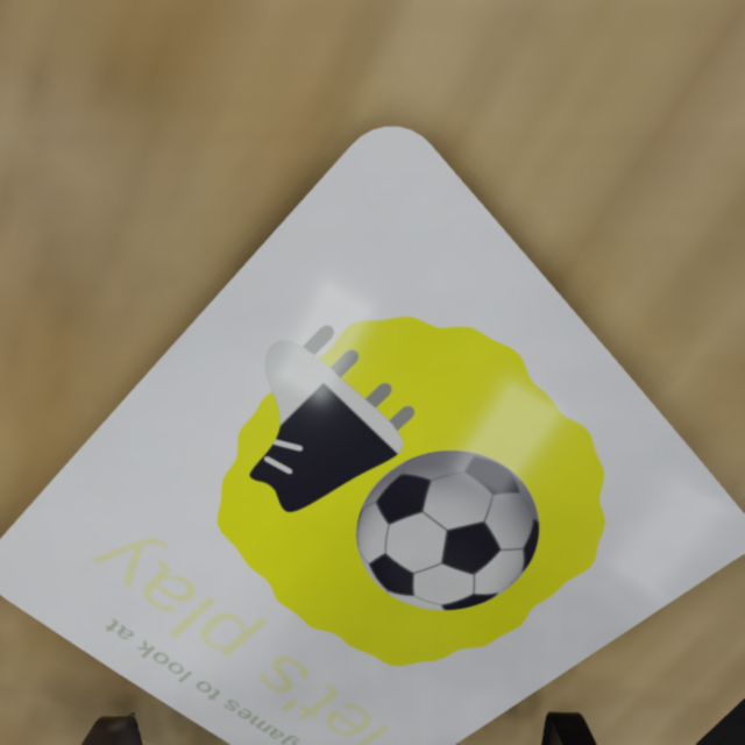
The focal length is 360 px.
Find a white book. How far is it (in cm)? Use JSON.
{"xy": [269, 511], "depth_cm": 5.8}
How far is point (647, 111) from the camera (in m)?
0.057
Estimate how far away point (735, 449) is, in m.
0.071
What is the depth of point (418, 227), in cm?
4.8
